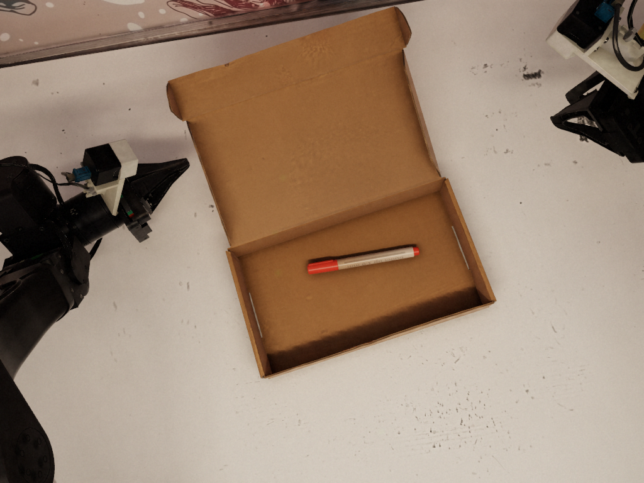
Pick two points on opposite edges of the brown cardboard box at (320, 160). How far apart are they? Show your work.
True size ≈ 37.4 cm
Edges: (281, 43), (381, 342)
Size in pixels = √((381 − 281)² + (342 − 43)²) = 315 px
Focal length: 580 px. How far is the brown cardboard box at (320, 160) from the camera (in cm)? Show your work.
Distance = focal length × true size ÷ size in pixels = 580 × 37.4 ÷ 315 = 68.9 cm
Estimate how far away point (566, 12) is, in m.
0.49
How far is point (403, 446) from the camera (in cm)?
67.2
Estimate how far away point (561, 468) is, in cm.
65.2
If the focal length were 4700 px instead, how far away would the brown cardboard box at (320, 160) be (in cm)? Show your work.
Distance = focal length × true size ÷ size in pixels = 4700 × 37.4 ÷ 315 = 558.0 cm
